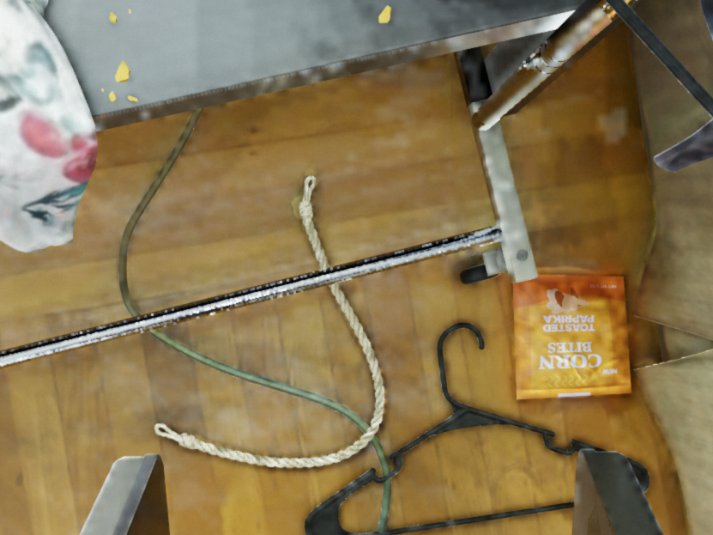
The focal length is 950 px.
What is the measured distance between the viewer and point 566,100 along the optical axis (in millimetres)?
1145

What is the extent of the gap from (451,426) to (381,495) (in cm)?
11.6

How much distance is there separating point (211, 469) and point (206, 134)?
39.0 cm

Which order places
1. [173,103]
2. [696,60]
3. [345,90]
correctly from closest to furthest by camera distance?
[173,103], [696,60], [345,90]

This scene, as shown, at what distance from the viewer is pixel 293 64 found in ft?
2.197

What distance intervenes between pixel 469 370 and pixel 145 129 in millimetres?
475

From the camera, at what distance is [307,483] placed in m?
1.109

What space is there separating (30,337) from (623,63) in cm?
77.6

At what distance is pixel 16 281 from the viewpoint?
1096 millimetres

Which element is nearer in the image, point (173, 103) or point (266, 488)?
point (173, 103)

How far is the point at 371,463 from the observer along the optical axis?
1.114 m

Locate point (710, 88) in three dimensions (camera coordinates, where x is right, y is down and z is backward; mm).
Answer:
(350, -177, -928)

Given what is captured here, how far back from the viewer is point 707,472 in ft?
3.414

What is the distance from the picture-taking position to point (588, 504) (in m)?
0.124

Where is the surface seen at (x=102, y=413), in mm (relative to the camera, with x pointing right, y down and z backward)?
(-292, 168, -1097)

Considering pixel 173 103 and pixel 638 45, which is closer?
pixel 173 103

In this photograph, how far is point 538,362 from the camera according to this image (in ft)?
3.633
